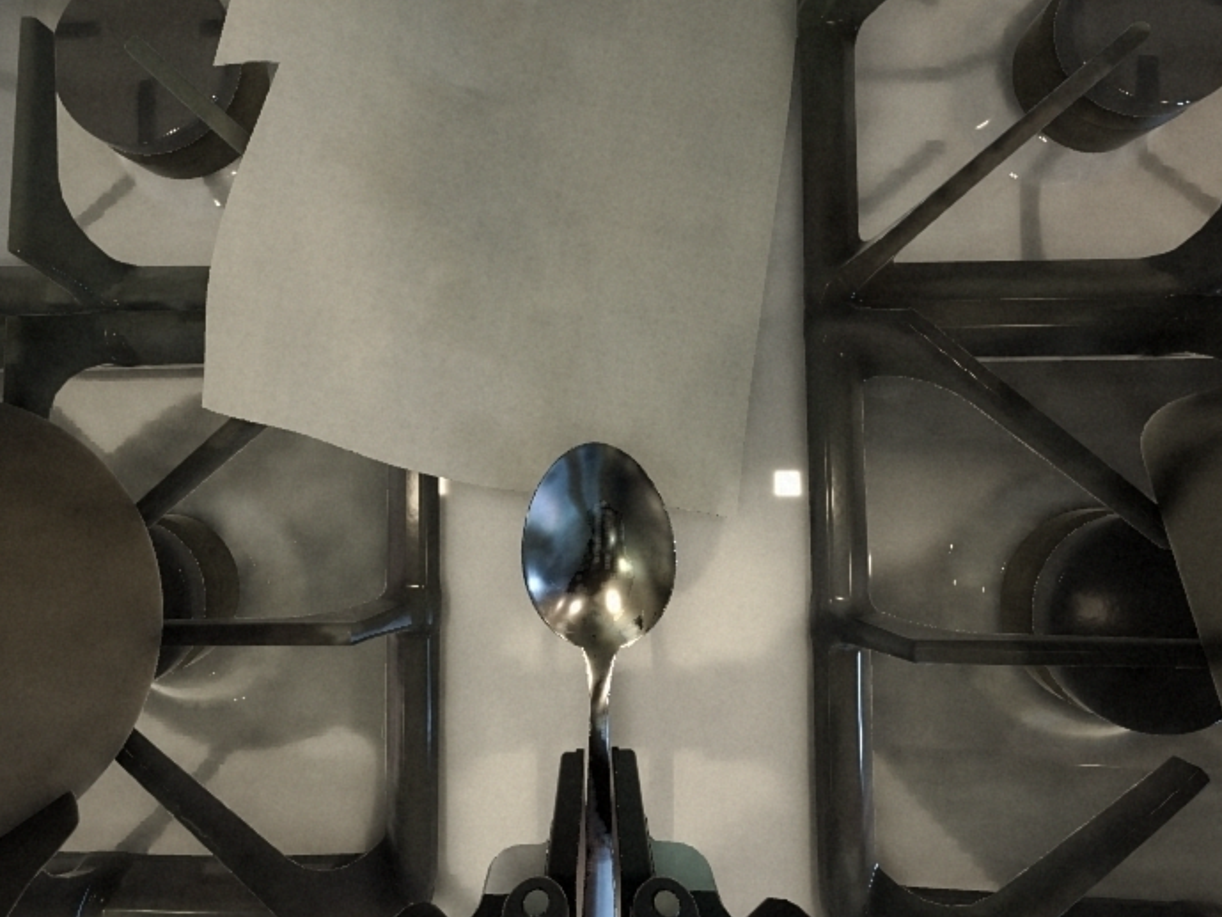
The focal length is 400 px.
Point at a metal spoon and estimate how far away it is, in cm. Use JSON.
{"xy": [577, 538], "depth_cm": 11.7}
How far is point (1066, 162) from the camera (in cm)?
17.6
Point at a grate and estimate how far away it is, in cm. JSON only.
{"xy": [852, 270], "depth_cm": 13.9}
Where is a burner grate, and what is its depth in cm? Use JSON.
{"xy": [853, 348], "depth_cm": 14.4}
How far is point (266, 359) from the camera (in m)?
0.123
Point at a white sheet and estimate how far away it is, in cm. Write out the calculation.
Pixel: (529, 222)
Endpoints: (269, 86), (781, 151)
Span in pixels = sqrt((781 - 269)**2 + (151 - 86)**2) = 516 px
Actual span ~ 18.0 cm
Distance = focal length * actual span / span in pixels = 400 * 18.0 / 516 = 14.0 cm
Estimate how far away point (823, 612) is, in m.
0.143
